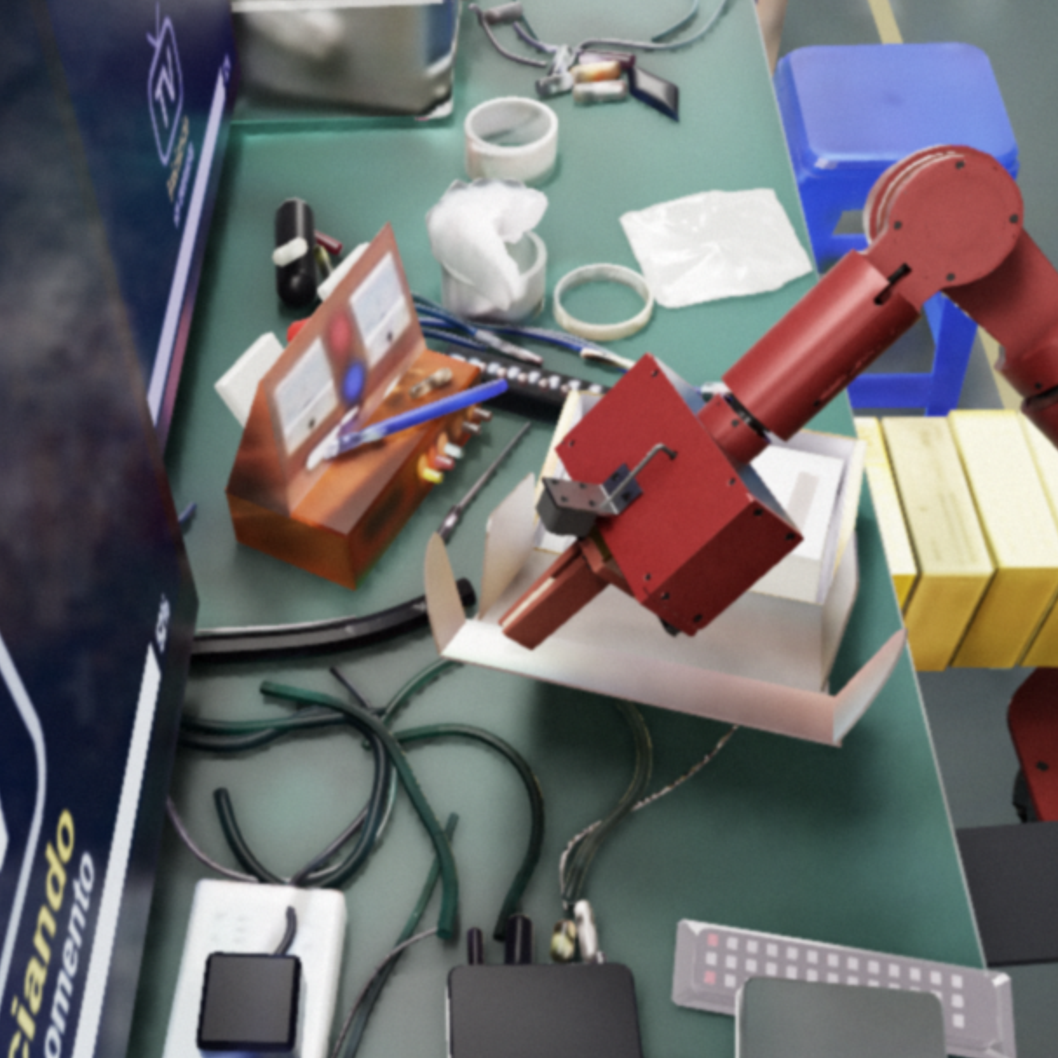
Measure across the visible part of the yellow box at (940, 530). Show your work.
Actual size ~ 25.3 cm
Edges: (927, 416), (954, 651)
Size in pixels = sqrt((954 - 927)**2 + (651 - 416)**2) = 237 px
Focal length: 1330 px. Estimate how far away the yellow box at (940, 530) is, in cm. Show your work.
Depth = focal length * actual size / size in pixels = 1330 * 25.3 / 237 = 142.0 cm
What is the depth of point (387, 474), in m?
0.984
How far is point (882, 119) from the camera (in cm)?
189.5
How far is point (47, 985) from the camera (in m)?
0.582
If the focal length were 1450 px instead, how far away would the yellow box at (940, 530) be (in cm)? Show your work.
Depth = focal length * actual size / size in pixels = 1450 * 25.3 / 237 = 154.8 cm
